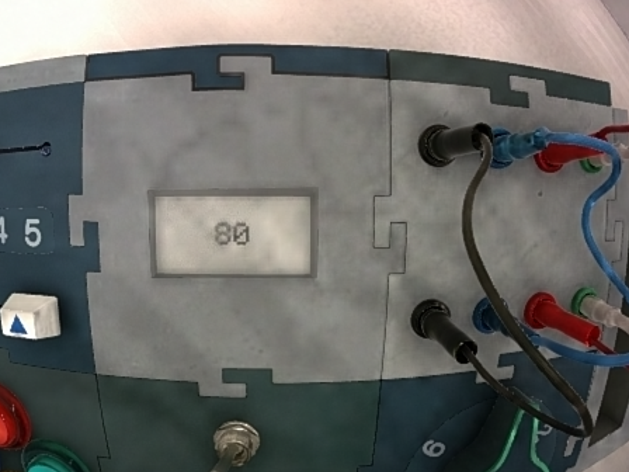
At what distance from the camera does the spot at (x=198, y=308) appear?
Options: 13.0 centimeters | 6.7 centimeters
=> 13.0 centimeters
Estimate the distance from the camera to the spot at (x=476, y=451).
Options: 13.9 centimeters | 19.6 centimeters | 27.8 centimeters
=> 13.9 centimeters
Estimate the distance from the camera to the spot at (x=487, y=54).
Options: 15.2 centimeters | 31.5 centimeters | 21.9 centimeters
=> 21.9 centimeters
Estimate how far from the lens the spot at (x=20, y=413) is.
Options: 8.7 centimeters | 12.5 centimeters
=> 12.5 centimeters
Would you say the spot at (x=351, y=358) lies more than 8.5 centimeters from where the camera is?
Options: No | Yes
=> Yes
